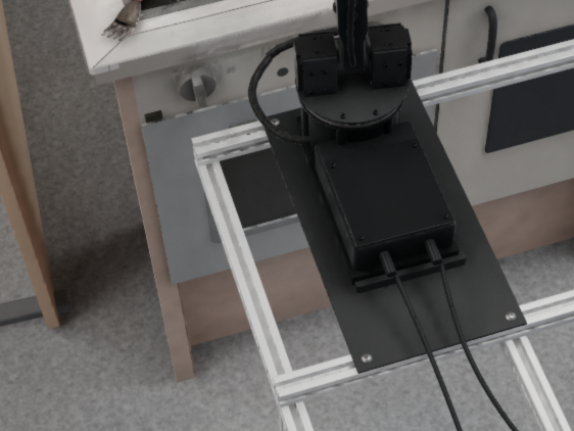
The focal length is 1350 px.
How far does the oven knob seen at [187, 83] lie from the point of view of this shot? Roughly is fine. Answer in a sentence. Its depth is about 1.4 meters.
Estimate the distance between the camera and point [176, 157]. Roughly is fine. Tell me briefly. 1.5 meters from the camera.
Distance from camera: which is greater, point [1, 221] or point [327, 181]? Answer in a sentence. I'd go with point [1, 221].
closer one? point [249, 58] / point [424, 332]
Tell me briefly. Point [424, 332].
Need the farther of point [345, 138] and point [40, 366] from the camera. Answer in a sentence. I'd go with point [40, 366].
